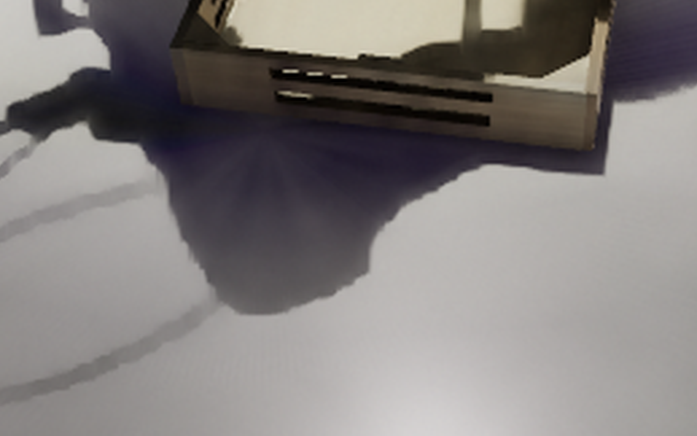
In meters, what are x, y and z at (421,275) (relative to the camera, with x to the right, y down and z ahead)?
(0.044, 0.035, 0.921)

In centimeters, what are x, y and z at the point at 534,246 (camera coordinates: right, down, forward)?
(11.5, 1.8, 93.1)

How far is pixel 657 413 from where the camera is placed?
844mm

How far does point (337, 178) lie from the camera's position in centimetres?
97.9

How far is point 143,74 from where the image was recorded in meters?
1.05

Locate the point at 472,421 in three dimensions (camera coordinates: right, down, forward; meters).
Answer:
(0.070, 0.115, 0.849)

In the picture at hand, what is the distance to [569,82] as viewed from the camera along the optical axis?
3.131 ft

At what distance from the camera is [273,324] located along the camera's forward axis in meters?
0.90

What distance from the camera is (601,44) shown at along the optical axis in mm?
973

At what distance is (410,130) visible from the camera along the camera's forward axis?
1.00 metres

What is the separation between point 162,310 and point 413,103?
21.2 cm

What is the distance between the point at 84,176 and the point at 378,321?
8.99 inches

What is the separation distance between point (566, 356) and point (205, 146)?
28.7cm

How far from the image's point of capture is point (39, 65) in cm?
106.7

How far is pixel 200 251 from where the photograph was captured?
3.100 feet
